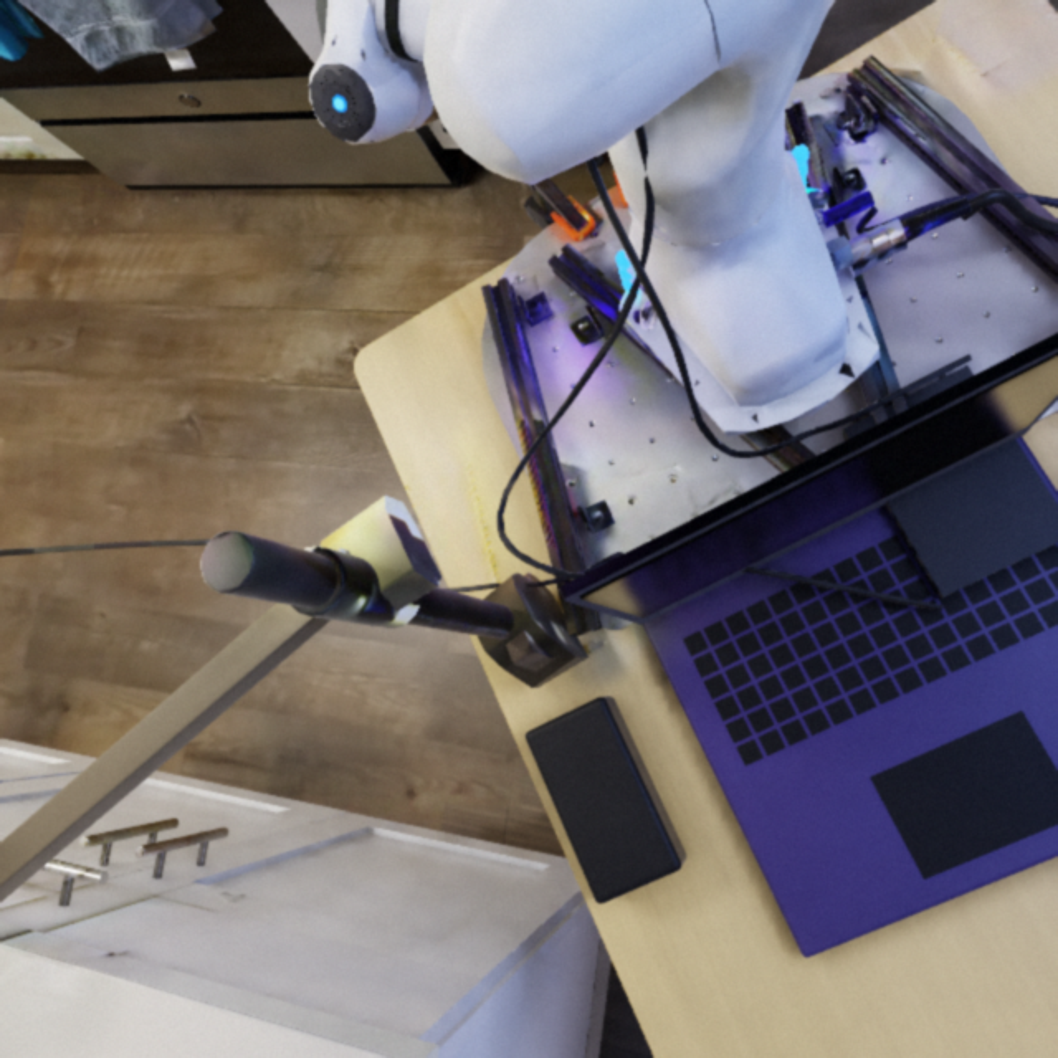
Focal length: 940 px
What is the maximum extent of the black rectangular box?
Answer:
14.4 centimeters
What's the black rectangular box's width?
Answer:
8.1 centimeters
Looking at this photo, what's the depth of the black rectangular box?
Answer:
72.7 centimeters
